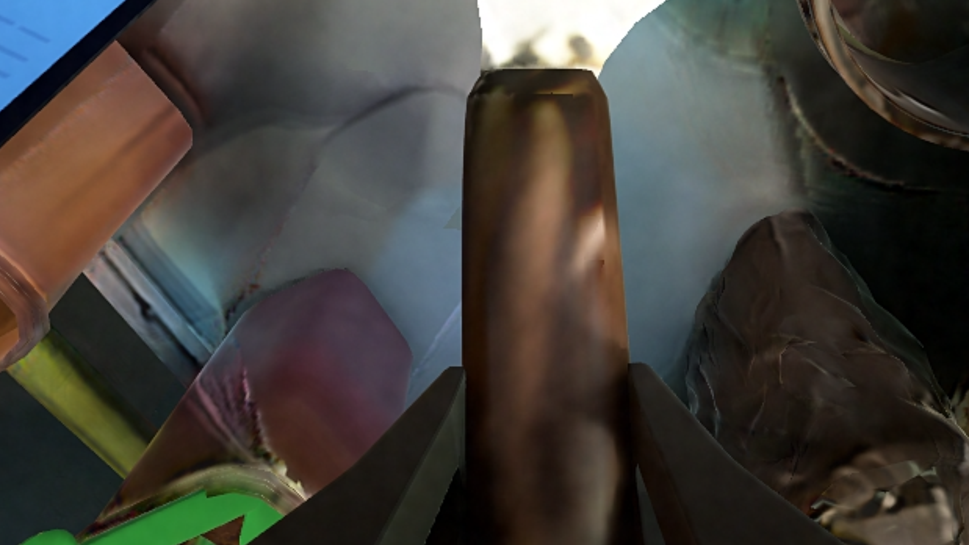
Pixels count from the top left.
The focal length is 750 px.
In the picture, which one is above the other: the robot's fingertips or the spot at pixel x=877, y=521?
the robot's fingertips
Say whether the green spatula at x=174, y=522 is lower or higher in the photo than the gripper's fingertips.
lower
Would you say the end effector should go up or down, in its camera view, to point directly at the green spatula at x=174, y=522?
down
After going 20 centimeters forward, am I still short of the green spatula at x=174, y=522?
no
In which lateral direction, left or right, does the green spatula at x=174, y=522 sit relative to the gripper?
left
